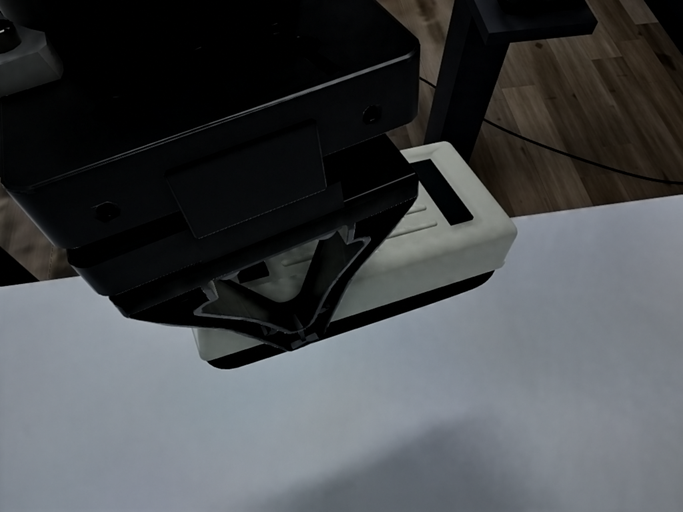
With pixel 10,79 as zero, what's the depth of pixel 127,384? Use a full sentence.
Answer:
With pixel 10,79 set to zero depth, pixel 127,384 sits at 210 mm.
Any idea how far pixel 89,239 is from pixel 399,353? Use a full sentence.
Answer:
The 3D distance between pixel 89,239 and pixel 399,353 comes to 241 mm.
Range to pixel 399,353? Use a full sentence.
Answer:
Pixel 399,353 is at a depth of 300 mm.
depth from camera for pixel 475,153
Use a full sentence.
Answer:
Pixel 475,153 sits 1360 mm from the camera.
